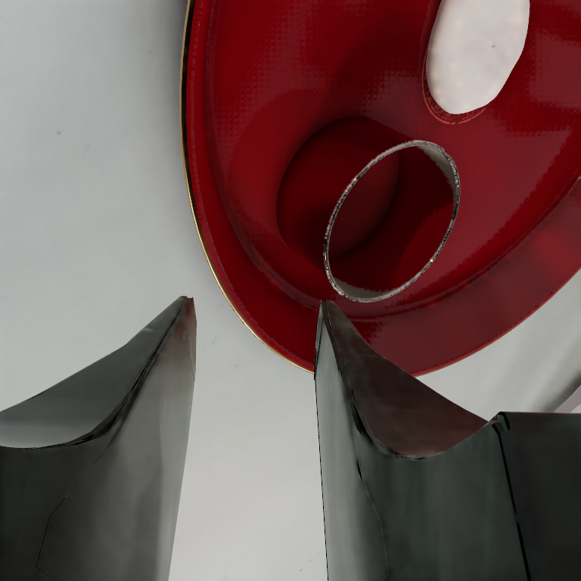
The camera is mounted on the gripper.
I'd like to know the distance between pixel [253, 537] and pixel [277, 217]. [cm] 20.9
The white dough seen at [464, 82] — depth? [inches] 10.6
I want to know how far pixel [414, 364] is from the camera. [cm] 32.9
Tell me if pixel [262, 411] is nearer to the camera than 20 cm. No.
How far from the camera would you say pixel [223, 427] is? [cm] 31.5
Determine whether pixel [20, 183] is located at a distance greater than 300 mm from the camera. No.
